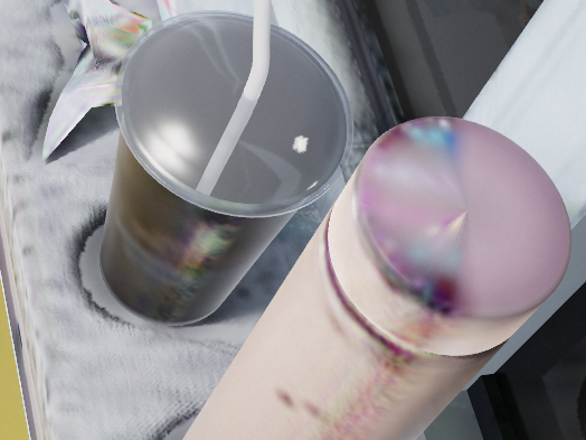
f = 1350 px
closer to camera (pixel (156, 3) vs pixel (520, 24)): pixel (520, 24)
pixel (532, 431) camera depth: 53.8 cm
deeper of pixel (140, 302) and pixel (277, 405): pixel (140, 302)
